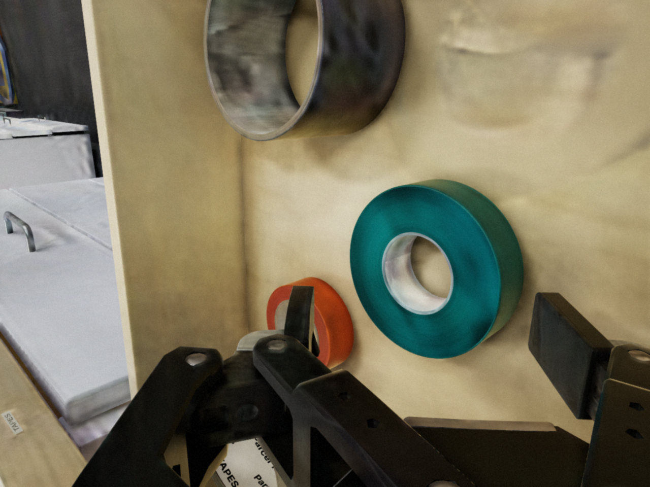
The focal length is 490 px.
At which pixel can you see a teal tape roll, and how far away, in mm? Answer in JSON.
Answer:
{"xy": [476, 258], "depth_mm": 178}

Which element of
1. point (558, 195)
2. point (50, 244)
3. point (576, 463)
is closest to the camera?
point (576, 463)

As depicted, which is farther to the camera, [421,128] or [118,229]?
[118,229]

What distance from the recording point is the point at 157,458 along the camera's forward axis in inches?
3.23

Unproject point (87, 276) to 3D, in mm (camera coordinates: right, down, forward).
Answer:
(-247, 34, 506)

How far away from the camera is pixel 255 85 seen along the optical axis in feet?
0.796

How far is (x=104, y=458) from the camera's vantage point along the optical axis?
82 millimetres

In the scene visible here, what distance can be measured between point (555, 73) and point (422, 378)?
145 millimetres

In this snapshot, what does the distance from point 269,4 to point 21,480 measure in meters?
0.264

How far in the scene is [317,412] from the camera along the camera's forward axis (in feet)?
0.293

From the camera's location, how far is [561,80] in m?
0.164

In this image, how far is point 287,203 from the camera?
0.281 m

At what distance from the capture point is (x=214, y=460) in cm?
11.3

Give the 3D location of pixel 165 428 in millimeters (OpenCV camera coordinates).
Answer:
(-29, 34, 89)

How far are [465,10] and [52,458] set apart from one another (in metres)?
0.291

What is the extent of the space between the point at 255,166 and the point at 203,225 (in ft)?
0.157

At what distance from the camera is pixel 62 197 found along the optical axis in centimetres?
84.4

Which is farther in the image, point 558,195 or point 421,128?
point 421,128
